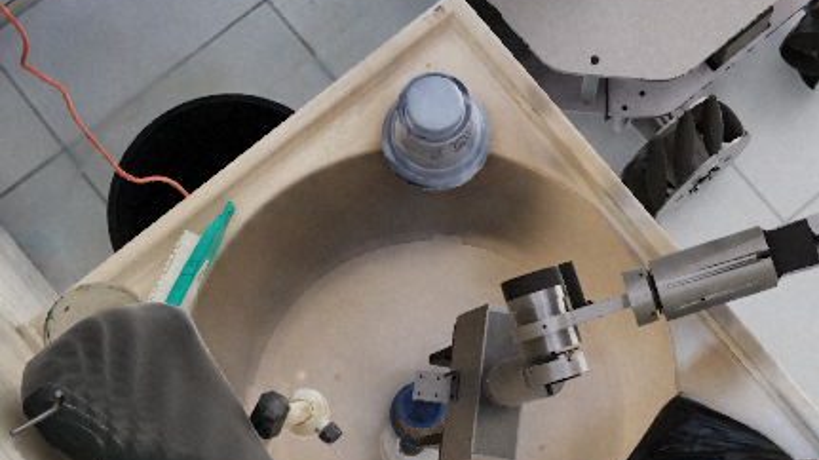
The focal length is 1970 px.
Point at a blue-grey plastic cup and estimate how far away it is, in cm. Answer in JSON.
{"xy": [438, 107], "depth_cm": 175.8}
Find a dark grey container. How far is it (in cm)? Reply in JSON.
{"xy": [133, 443], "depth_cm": 127.2}
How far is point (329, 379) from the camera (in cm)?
203.4
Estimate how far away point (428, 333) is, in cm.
204.6
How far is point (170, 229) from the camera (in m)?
1.830
